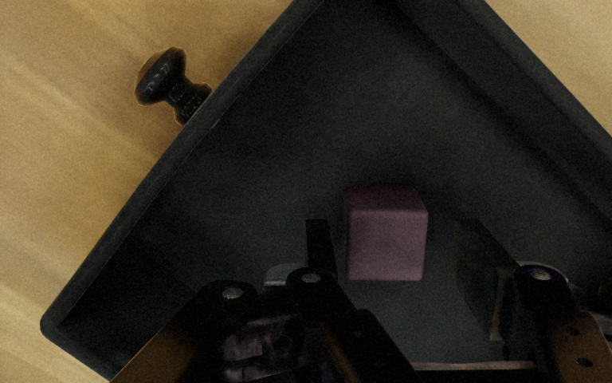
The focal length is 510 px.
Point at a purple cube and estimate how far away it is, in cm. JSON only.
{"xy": [368, 244], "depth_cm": 16.3}
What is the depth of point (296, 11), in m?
0.108
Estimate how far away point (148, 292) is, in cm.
17.5
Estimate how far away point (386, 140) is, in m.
0.177
